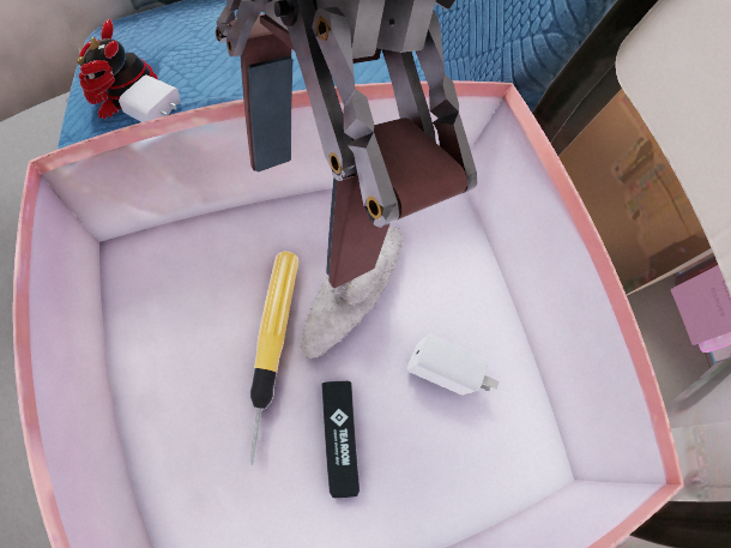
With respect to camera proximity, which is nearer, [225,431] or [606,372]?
[606,372]

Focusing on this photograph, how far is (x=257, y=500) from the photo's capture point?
9.27 inches

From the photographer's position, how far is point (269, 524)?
23.0 cm

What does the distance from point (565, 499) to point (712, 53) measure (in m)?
0.31

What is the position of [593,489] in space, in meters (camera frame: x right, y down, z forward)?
(0.168, 0.161, 0.229)

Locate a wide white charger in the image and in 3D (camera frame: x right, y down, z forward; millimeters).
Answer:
(144, 95), at (-222, -177, 325)

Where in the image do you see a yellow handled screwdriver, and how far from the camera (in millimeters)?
[272,333], 260 millimeters

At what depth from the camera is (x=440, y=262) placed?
325 millimetres

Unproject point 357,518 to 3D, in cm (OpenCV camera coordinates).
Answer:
(-0.9, 17.0, 24.0)

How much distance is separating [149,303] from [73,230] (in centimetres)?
8.2

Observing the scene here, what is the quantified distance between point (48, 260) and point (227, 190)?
144 millimetres

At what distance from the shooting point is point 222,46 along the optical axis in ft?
1.29

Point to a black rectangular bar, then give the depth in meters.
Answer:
(333, 423), 0.249 meters

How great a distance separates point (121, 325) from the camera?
265 mm

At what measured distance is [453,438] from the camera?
0.27 metres

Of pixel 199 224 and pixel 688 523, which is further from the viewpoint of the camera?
pixel 199 224

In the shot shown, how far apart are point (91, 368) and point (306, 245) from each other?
0.19 meters

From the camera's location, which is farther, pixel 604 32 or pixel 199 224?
pixel 199 224

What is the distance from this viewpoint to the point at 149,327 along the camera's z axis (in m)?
0.27

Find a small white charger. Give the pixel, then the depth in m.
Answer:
[429,363], 0.248 m

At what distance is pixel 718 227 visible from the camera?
0.14 m
